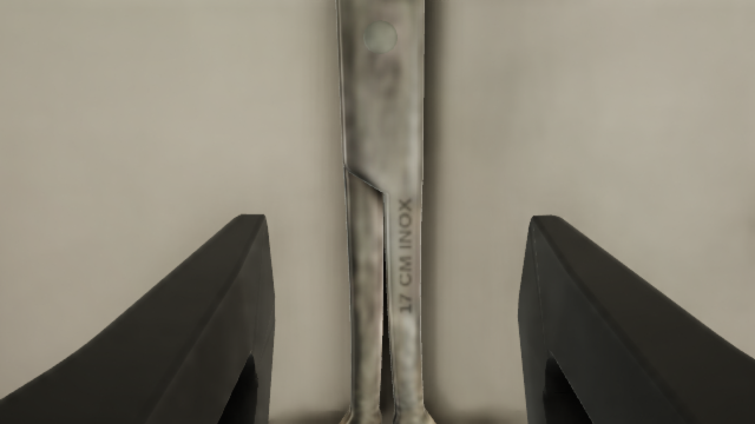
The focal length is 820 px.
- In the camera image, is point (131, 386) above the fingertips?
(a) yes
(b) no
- (b)
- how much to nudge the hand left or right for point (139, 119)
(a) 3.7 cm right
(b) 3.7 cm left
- (b)
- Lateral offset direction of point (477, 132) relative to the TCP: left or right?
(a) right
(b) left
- (a)
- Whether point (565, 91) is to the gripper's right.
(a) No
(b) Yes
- (b)
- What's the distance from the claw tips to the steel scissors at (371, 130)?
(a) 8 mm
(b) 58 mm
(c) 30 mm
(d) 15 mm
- (c)
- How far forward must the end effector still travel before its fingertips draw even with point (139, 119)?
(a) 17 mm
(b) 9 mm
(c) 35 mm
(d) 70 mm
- (c)
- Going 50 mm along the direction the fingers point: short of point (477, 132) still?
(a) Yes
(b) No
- (b)
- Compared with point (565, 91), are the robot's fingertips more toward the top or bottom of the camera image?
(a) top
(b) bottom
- (b)
